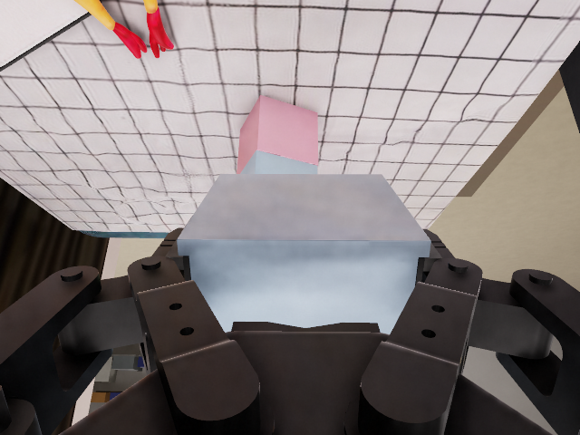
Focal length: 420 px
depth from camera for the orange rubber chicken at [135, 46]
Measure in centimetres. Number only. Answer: 37.5
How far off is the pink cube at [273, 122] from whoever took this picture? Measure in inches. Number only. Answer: 17.6
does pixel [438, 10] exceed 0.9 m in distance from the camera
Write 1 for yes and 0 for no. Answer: 0
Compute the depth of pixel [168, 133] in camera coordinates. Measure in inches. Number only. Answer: 20.7
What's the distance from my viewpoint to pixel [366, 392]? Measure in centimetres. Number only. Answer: 5.8
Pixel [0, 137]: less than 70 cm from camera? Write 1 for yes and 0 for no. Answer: 1
